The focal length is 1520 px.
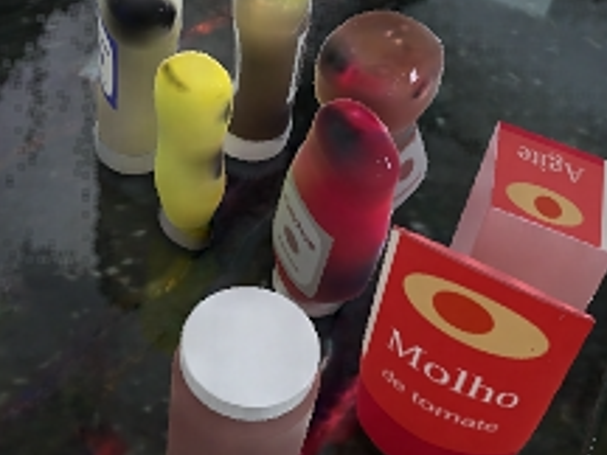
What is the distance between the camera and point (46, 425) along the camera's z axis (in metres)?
0.84

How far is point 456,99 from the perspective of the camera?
101.3 cm

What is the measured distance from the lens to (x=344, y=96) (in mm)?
811

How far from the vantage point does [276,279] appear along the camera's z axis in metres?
0.90

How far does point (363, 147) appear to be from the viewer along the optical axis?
77.4cm

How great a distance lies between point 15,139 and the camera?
952mm

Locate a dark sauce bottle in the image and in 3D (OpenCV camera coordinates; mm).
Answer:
(271, 71), at (-19, -91, 888)

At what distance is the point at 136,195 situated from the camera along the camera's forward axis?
93.8cm

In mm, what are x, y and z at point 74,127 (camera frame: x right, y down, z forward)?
(-146, -63, 962)

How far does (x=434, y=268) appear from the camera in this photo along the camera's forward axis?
742 mm

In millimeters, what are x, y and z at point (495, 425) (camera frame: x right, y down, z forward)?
(96, 99, 796)

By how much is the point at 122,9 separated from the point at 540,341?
0.28 metres
